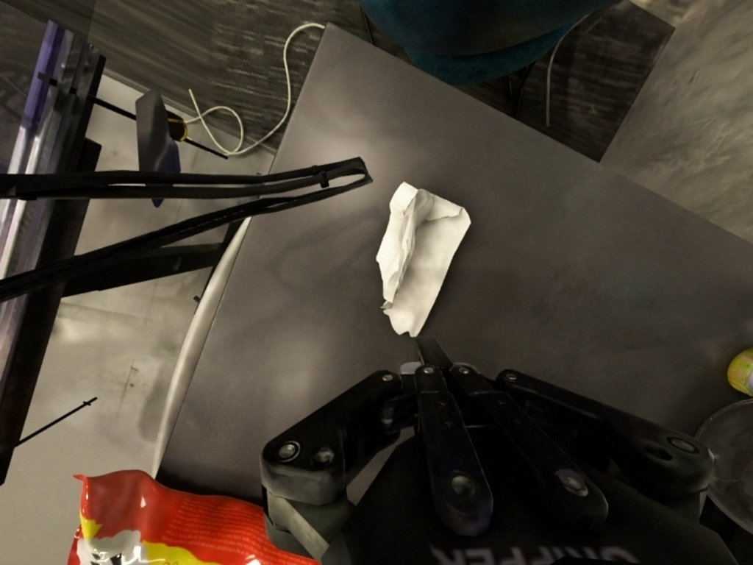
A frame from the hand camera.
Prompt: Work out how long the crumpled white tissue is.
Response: 0.110 m

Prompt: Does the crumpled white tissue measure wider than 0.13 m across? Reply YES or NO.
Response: NO

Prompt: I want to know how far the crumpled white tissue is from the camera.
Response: 0.233 m

